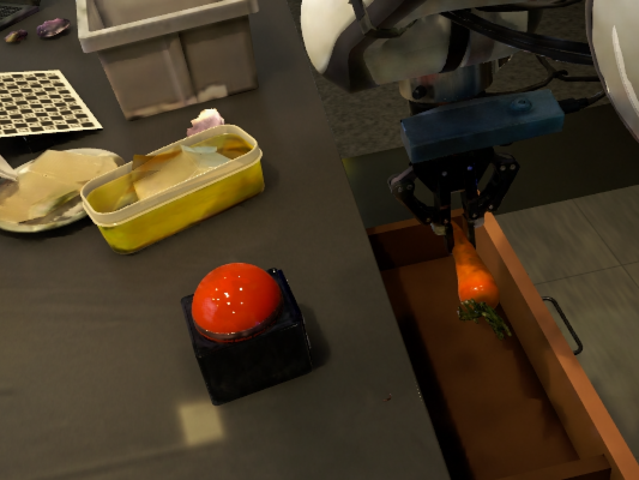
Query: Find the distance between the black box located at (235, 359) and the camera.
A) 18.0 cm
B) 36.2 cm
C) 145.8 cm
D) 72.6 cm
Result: D) 72.6 cm
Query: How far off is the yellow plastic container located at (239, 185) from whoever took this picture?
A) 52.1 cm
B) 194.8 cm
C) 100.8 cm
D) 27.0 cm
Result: C) 100.8 cm
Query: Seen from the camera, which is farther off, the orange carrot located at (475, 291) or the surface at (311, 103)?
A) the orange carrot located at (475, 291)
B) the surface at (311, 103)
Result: B) the surface at (311, 103)
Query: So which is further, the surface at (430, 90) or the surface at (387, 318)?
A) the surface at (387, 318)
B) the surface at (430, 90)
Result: A) the surface at (387, 318)
